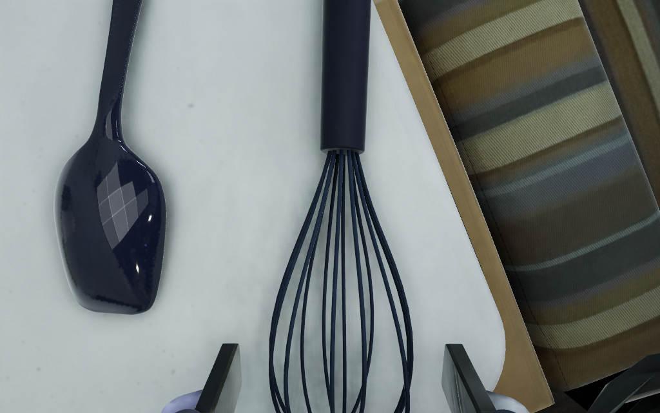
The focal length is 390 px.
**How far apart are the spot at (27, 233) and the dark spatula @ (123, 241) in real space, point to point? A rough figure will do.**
7 centimetres.

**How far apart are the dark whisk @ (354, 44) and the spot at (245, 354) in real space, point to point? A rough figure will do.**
16 centimetres.

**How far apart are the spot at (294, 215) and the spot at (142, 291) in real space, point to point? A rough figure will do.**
8 centimetres.

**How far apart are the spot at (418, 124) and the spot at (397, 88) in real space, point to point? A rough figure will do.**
2 centimetres.

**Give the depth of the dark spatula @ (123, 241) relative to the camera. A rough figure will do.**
18 centimetres.

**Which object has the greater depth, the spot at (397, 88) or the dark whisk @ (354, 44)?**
The spot at (397, 88).

